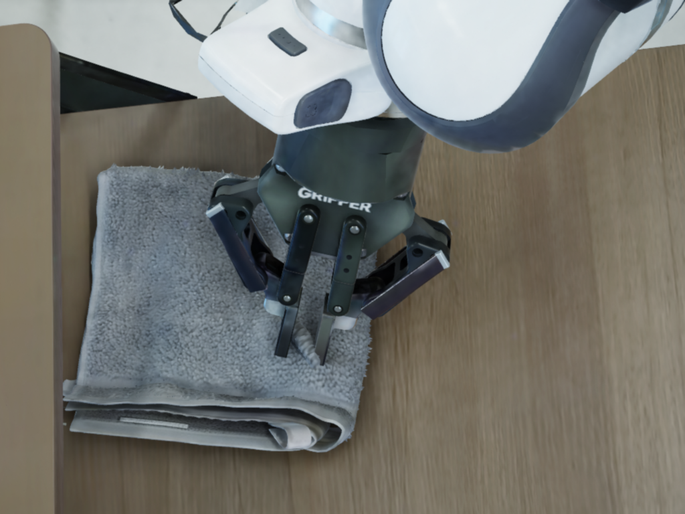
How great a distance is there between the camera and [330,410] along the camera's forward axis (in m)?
0.942

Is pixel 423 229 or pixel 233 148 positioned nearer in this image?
pixel 423 229

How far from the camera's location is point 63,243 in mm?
1025

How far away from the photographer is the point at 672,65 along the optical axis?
3.306 ft

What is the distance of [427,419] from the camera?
963 mm

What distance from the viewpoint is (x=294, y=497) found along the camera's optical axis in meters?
0.960

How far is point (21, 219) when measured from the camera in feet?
2.924

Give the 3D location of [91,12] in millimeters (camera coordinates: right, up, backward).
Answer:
(-283, 276, -1879)

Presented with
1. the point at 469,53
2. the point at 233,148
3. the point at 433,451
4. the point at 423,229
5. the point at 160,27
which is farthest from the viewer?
the point at 160,27

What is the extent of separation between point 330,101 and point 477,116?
5.19 inches

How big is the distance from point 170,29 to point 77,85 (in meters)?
0.813

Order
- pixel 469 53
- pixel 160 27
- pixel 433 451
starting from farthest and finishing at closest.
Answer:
pixel 160 27, pixel 433 451, pixel 469 53

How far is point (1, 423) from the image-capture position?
0.859 metres

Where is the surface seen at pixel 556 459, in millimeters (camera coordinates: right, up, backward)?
(122, -115, -946)

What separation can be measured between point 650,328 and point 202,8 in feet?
3.319

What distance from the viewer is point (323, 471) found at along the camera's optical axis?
96.2 cm

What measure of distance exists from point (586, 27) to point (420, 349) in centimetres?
37.0

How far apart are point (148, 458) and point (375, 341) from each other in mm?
150

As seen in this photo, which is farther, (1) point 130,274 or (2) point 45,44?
(1) point 130,274

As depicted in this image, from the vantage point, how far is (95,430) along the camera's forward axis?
37.16 inches

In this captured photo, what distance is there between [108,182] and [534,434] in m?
0.292

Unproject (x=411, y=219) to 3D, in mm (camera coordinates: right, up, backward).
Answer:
(36, 20, -876)

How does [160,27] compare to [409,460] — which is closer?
[409,460]
